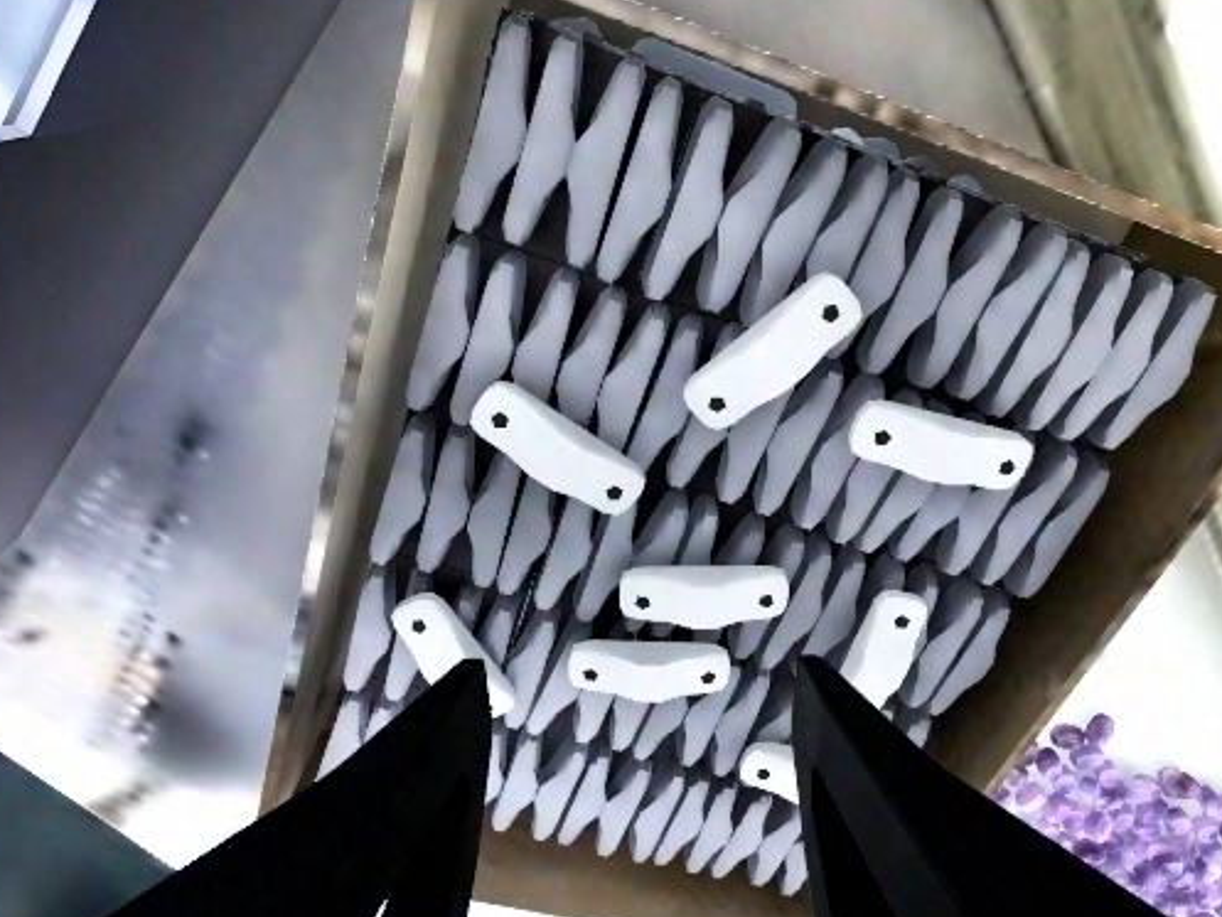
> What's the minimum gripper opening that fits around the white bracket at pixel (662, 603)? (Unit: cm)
It's about 1.1 cm across.
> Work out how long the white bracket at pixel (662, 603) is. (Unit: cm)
Around 2.9 cm, longest side.
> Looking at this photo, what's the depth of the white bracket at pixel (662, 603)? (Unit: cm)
It's roughly 14.3 cm from the lens.
